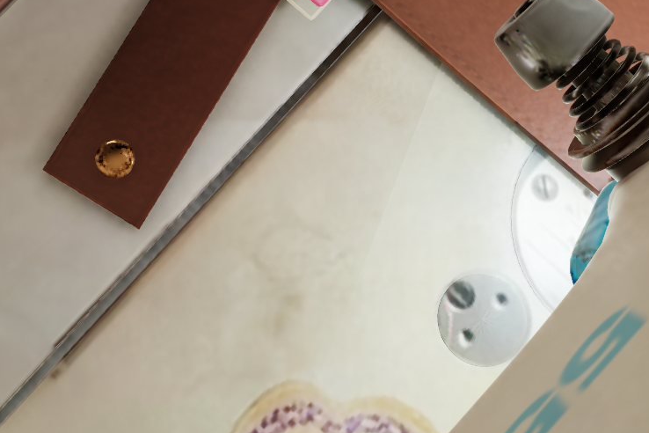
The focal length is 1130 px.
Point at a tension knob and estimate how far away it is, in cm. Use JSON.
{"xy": [562, 28], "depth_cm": 17.7}
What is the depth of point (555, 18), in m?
0.178
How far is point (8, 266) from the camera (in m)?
0.293
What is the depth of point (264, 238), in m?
0.296
